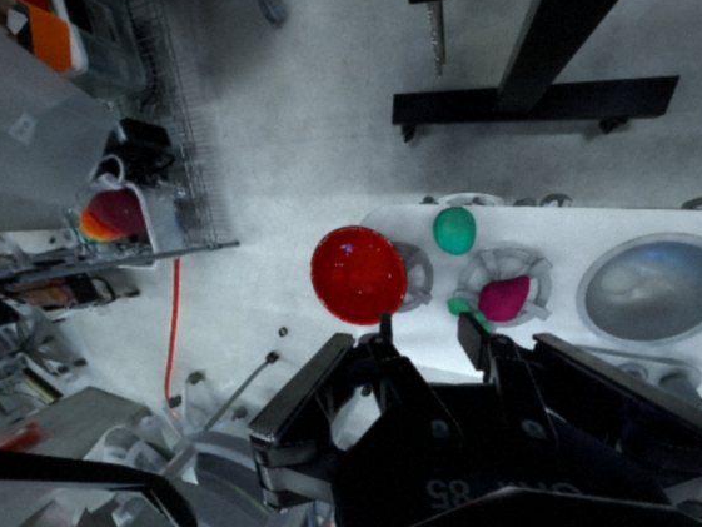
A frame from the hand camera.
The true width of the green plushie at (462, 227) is 5.7 cm.
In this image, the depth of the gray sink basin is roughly 33.2 cm.
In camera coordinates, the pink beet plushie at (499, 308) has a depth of 32.2 cm.
